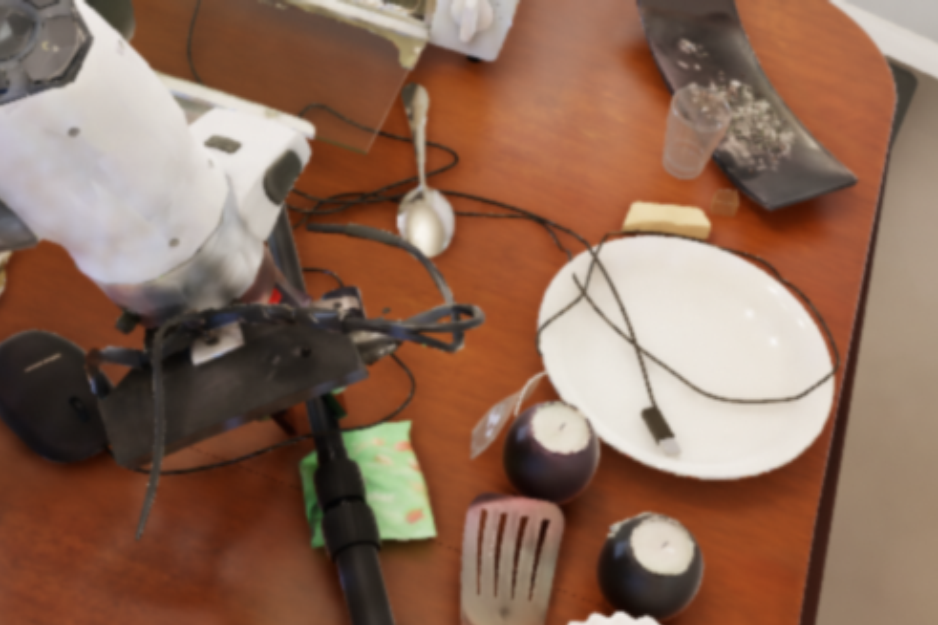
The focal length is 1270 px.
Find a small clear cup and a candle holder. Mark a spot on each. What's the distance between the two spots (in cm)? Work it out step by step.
Small clear cup: at (682, 159), depth ≈ 105.2 cm
Candle holder: at (654, 562), depth ≈ 76.6 cm
Difference in the image plane ≈ 29.0 cm
Depth difference = 105.2 − 76.6 = 28.6 cm
Total distance = √(difference in the image plane² + depth difference²) = √(29.0² + 28.6²) = 40.7 cm
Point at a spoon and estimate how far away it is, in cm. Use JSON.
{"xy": [432, 209], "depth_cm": 97.5}
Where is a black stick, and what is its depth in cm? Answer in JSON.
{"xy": [354, 557], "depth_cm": 75.8}
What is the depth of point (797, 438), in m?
0.885
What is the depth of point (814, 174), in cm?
107.1
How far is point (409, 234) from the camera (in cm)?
96.4
